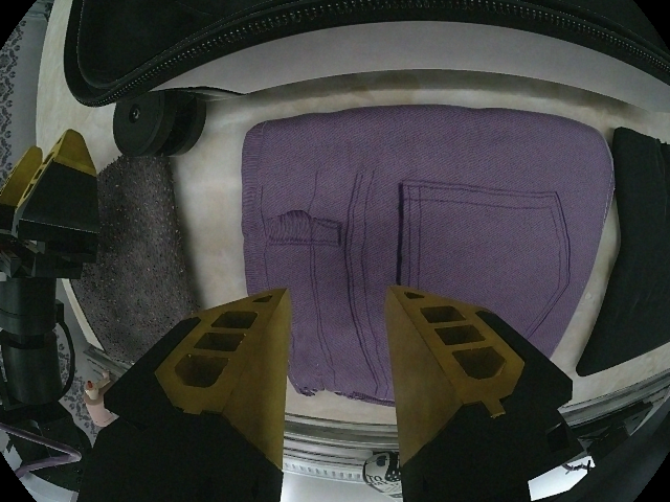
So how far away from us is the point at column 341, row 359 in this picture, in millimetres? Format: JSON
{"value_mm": 192}
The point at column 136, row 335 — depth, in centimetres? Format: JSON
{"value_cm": 21.4}
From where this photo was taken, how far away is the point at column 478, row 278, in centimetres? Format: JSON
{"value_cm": 15.1}
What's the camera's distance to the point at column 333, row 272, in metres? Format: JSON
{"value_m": 0.169}
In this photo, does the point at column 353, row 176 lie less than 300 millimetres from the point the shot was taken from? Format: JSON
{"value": true}
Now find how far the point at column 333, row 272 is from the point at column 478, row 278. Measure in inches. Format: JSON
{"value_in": 3.7}
